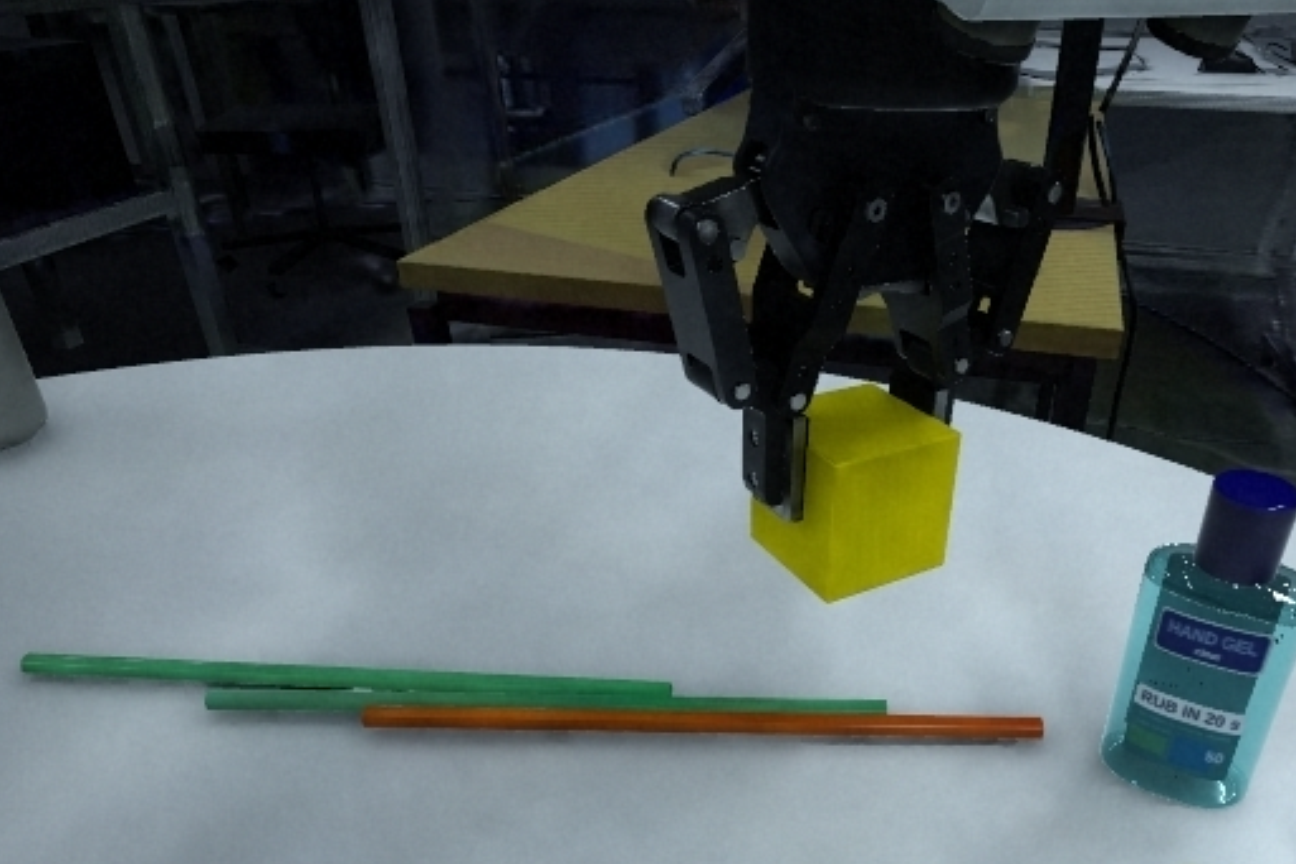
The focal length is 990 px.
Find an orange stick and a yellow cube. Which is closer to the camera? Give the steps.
Orange stick: at (903, 723), depth ≈ 35.8 cm
Yellow cube: at (865, 516), depth ≈ 30.9 cm
Depths: 30.9 < 35.8
Closer: yellow cube
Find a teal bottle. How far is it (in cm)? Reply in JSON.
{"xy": [1211, 723], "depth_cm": 31.5}
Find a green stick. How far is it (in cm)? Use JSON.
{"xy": [44, 665], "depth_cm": 38.1}
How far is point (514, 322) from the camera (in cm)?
86.1
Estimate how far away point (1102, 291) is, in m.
0.795
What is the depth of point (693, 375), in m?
0.289
